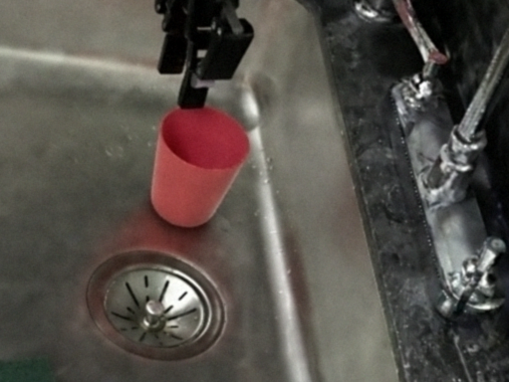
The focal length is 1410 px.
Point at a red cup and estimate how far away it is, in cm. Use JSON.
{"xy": [191, 145], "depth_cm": 122.7}
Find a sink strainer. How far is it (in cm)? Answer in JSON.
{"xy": [169, 315], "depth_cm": 117.1}
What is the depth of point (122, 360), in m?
1.097
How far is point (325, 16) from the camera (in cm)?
123.6
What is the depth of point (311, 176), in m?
1.202
